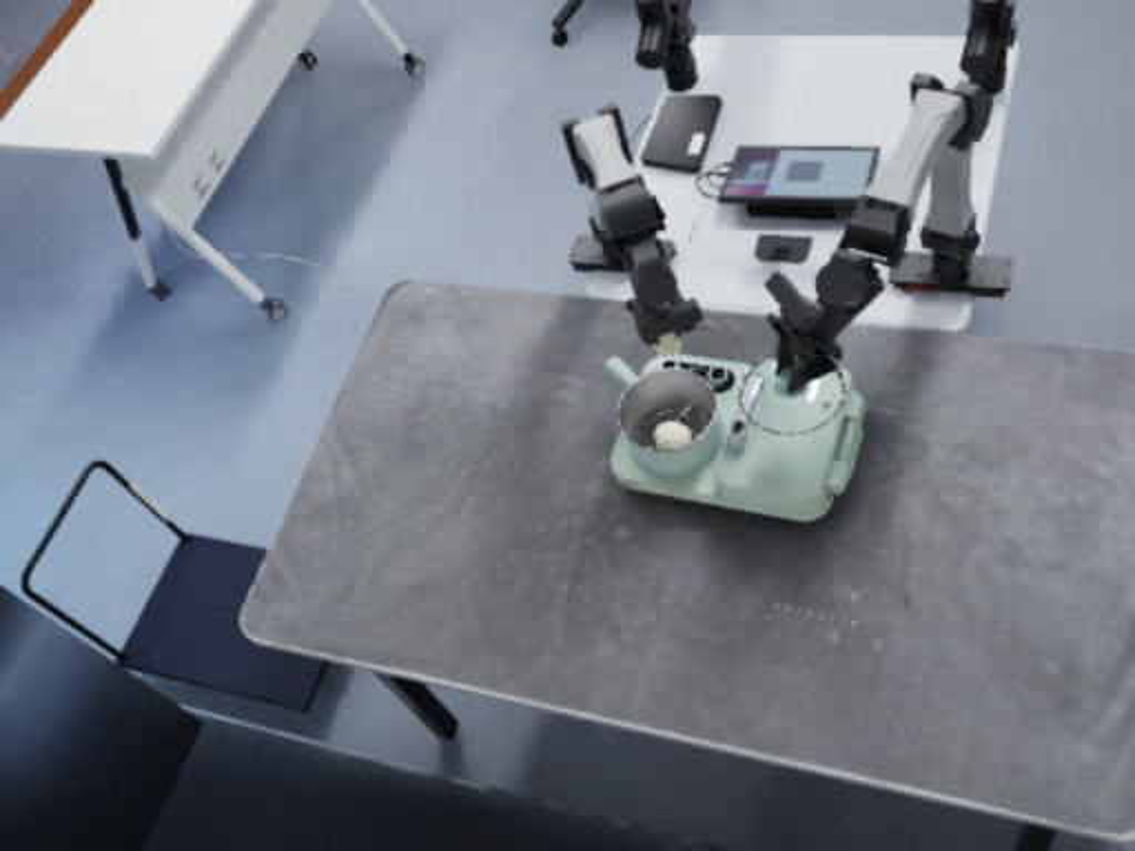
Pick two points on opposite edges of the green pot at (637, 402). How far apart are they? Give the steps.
True span ≈ 17.8 cm
Edges: (657, 370), (684, 476)
Apparent span = √((684 - 657)² + (476 - 370)²) = 109 px
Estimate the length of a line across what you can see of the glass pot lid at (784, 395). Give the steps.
True span ≈ 15.1 cm
Edges: (740, 383), (839, 410)
Apparent span = √((839 - 740)² + (410 - 383)²) = 103 px
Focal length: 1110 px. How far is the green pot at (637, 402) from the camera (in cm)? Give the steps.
Distance from the camera = focal length · true span / apparent span = 1110 · 17.8 / 109 = 181.3 cm
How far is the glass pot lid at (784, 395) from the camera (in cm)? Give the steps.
Distance from the camera = focal length · true span / apparent span = 1110 · 15.1 / 103 = 162.7 cm
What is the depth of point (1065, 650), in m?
1.52
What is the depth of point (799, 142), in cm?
215.6
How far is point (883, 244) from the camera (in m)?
1.46
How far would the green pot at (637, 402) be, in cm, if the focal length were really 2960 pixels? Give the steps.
Distance from the camera = focal length · true span / apparent span = 2960 · 17.8 / 109 = 483.4 cm
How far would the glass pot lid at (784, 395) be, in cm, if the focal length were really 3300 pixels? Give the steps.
Distance from the camera = focal length · true span / apparent span = 3300 · 15.1 / 103 = 483.8 cm
